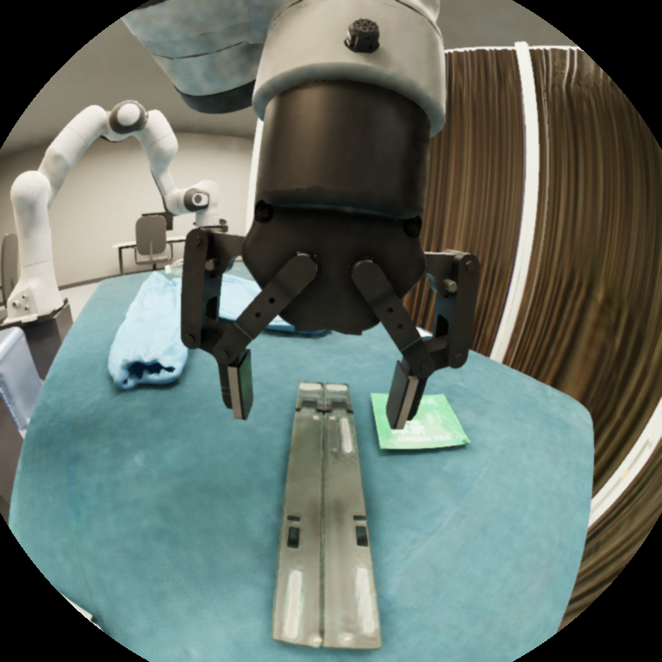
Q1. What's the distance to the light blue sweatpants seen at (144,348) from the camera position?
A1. 28.8 cm

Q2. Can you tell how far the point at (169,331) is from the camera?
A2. 35.4 cm

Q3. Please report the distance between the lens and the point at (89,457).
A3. 14.7 cm

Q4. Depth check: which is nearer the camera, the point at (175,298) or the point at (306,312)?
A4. the point at (306,312)

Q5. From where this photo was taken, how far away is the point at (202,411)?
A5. 24.6 cm

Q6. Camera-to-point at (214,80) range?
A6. 10.1 cm

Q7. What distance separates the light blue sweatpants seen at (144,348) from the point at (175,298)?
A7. 26.7 cm

